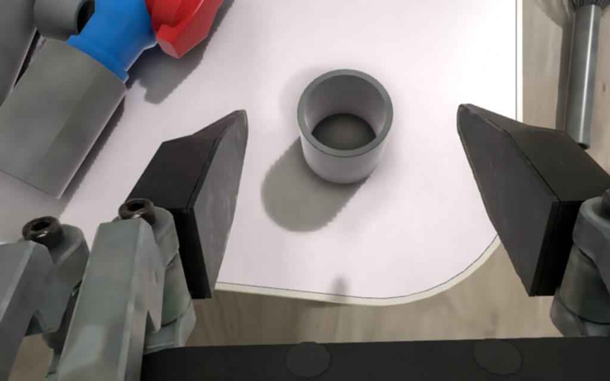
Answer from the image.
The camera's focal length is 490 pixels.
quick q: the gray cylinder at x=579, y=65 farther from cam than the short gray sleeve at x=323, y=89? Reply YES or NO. YES.
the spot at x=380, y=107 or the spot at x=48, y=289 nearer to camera The spot at x=48, y=289.
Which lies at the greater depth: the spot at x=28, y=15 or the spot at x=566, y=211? The spot at x=28, y=15.
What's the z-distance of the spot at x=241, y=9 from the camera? 22.1 centimeters.
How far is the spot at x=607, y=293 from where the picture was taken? 7.2 centimeters.
